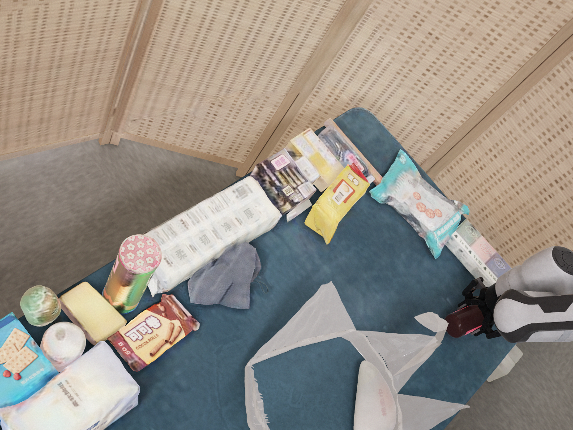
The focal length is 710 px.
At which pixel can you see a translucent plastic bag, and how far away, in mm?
(312,316), 1417 mm

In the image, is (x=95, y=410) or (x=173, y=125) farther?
(x=173, y=125)

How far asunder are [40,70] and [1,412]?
42.36 inches

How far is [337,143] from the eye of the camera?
1718 mm

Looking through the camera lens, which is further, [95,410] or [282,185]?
[282,185]

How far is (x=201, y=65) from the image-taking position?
6.919 ft

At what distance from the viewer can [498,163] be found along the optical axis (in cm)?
210.2

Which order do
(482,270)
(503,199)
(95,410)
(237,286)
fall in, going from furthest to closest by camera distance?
1. (503,199)
2. (482,270)
3. (237,286)
4. (95,410)

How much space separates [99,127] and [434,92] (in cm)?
108.6

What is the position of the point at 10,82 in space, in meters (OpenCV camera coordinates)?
(-0.740, -0.356, 1.912)

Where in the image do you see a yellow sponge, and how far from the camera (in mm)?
(88, 311), 1322 mm

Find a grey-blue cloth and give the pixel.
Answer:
[228, 286]

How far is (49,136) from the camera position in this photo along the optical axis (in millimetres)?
2250

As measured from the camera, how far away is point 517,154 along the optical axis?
204.0cm

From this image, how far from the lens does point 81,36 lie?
1.883 meters

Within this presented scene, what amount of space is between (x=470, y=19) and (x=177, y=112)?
971mm

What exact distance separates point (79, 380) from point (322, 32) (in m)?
1.181

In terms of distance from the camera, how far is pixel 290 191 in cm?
160.3

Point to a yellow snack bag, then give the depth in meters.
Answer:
(334,197), 1.587 meters

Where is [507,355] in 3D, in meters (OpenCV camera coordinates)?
(0.796, 0.505, 2.563)

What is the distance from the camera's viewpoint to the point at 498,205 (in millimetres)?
2163
